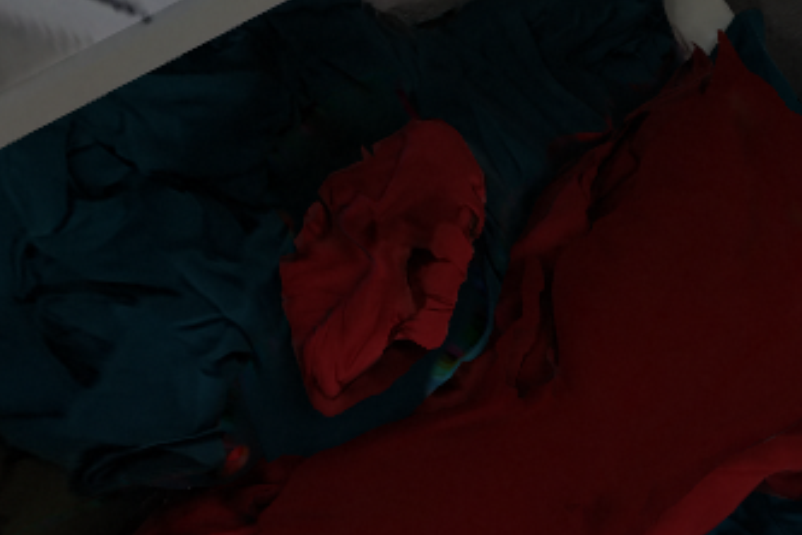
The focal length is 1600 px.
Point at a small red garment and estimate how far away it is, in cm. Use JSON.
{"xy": [367, 218], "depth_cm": 84.1}
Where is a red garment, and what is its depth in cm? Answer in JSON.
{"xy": [697, 319], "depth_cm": 87.1}
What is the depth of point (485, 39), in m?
1.035
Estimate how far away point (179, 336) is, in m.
0.842
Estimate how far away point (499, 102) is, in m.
1.002
